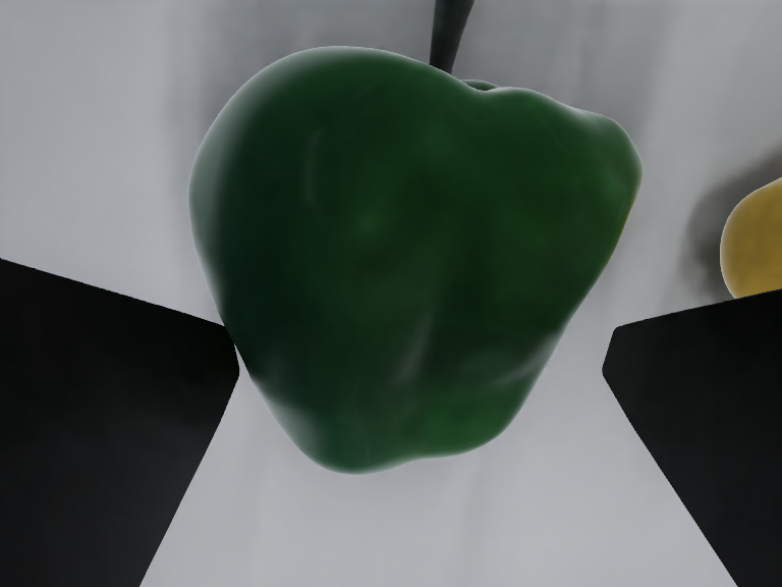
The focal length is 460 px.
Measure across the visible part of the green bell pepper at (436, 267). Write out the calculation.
Physical size ≈ 6.7 cm
Endpoints: (233, 94), (547, 362)
Size in pixels = √((547 - 233)² + (362 - 94)²) = 413 px
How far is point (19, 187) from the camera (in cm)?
12.1
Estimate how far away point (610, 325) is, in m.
0.16
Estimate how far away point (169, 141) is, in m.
0.12
